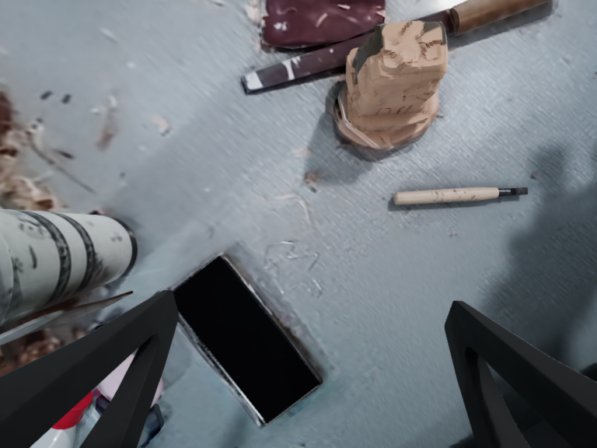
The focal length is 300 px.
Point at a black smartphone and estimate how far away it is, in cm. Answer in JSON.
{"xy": [239, 339], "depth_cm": 30.4}
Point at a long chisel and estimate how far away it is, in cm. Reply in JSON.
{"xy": [318, 58], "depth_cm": 29.7}
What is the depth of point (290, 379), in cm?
30.4
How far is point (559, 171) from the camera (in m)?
0.302
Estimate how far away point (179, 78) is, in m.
0.309
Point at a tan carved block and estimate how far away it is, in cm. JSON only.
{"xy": [397, 63], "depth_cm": 20.8}
